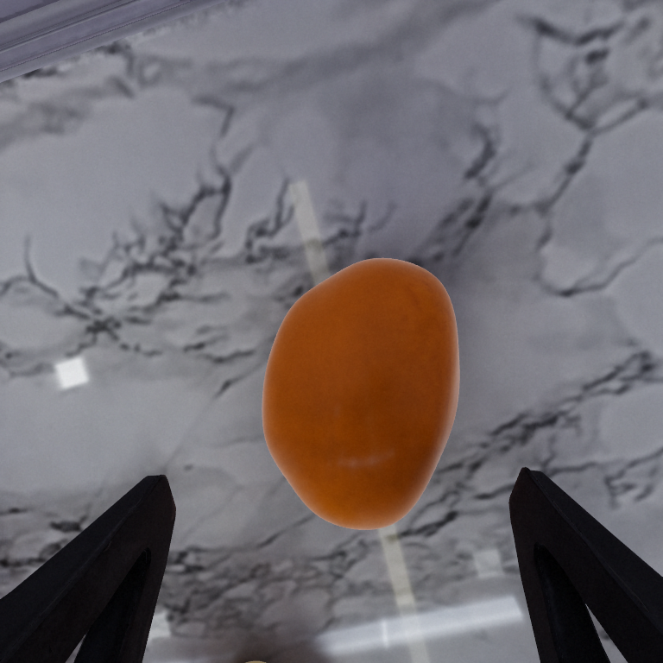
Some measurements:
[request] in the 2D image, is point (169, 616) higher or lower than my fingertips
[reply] Point (169, 616) is lower in the 2D image.
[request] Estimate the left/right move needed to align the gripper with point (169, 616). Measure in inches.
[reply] Roughly 2.9 inches left for point (169, 616).
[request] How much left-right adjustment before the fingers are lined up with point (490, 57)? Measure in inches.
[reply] Estimate: 2.3 inches right.
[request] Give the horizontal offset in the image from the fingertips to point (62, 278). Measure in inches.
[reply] About 4.6 inches left.
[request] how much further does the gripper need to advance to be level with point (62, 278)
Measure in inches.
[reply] About 3.9 inches, forward only.
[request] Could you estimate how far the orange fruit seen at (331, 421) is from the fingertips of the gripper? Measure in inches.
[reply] Looks like 0.7 inches.
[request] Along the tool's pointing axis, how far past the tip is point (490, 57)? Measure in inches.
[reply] 4.8 inches ahead.
